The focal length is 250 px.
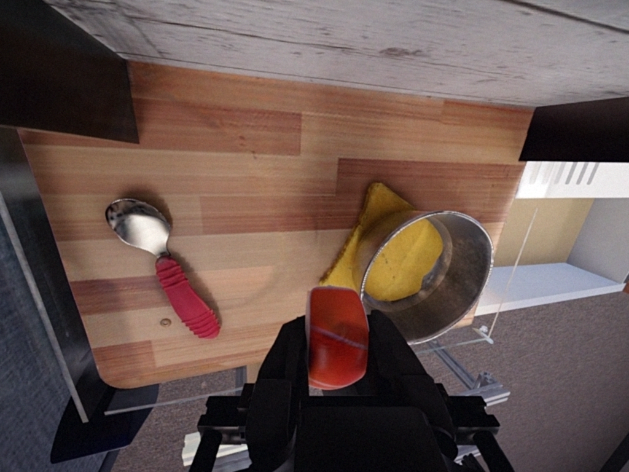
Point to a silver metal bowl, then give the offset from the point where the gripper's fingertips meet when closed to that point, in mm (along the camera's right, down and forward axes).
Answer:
(438,291), offset (109, 4, 113)

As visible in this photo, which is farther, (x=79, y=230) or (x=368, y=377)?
(x=79, y=230)

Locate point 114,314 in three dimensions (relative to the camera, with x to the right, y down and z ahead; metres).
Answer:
(-0.153, 0.060, 0.188)

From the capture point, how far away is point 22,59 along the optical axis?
73 millimetres

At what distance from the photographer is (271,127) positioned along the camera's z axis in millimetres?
172

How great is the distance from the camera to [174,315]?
0.201 metres

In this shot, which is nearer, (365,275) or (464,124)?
(365,275)

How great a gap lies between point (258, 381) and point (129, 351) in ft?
0.598

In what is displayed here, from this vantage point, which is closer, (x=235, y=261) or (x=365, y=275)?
(x=365, y=275)

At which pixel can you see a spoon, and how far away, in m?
(132, 228), 0.167 m

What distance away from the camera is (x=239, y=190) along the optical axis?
0.593ft

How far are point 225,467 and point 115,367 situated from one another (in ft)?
0.674

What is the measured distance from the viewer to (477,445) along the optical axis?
0.257 feet

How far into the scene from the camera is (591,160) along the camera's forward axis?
0.628 ft

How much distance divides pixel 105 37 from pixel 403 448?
178mm

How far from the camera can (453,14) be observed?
0.246 ft

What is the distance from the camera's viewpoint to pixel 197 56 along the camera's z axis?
0.409 feet

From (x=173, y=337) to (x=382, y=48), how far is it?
245 millimetres

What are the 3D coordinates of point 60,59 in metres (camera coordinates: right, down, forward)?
(-0.091, -0.063, 0.088)
